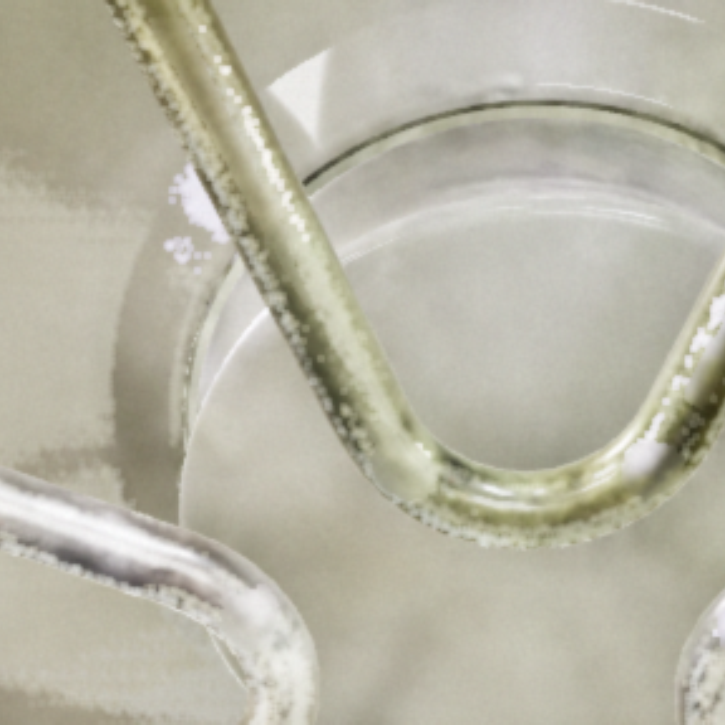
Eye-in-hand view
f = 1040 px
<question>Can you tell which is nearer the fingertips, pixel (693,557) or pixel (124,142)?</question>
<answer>Pixel (693,557).</answer>
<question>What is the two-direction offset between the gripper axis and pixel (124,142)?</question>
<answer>Left by 1.9 in, up by 1.6 in.</answer>
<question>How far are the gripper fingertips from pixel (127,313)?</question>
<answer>Around 2.9 in.</answer>
